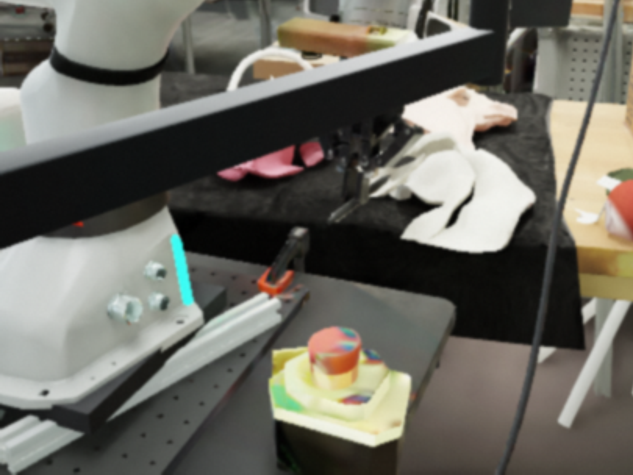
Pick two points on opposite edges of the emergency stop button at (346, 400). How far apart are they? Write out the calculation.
Physical span ≈ 10.7 cm
Opposite edges: (270, 400), (407, 400)
Span in the image = 407 − 270 = 137 px
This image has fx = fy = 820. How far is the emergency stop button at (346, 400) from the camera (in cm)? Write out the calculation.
Depth = focal length × physical span ÷ span in the image = 820 × 10.7 ÷ 137 = 64.0 cm
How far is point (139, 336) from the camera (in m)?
0.71
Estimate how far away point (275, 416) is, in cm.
63.5
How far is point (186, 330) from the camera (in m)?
0.73
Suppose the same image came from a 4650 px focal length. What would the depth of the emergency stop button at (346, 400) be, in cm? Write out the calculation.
Depth = focal length × physical span ÷ span in the image = 4650 × 10.7 ÷ 137 = 363.2 cm
